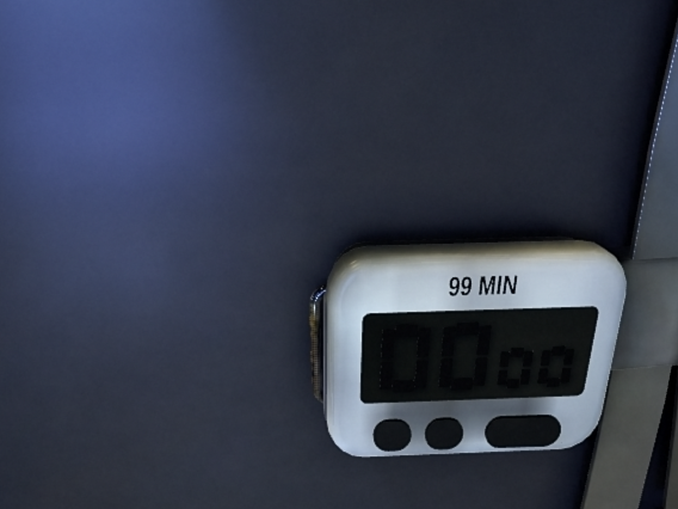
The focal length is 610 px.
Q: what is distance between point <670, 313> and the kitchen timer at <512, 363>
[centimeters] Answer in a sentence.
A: Point <670, 313> and the kitchen timer at <512, 363> sit about 5.4cm from each other.
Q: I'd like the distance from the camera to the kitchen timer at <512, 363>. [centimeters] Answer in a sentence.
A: Seen from the camera, the kitchen timer at <512, 363> lies at a depth of 17.0cm.
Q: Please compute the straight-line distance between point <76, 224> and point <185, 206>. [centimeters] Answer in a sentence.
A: Taking depth into account, point <76, 224> and point <185, 206> are 3.0cm apart.
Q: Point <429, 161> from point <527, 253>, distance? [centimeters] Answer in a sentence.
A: Point <429, 161> and point <527, 253> are 3.6cm apart.
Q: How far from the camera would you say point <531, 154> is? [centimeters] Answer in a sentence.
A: Point <531, 154> is at a depth of 17.2cm.
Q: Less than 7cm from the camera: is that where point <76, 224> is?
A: No
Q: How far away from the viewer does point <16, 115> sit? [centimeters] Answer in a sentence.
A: The distance between the lens and point <16, 115> is 15.0cm.
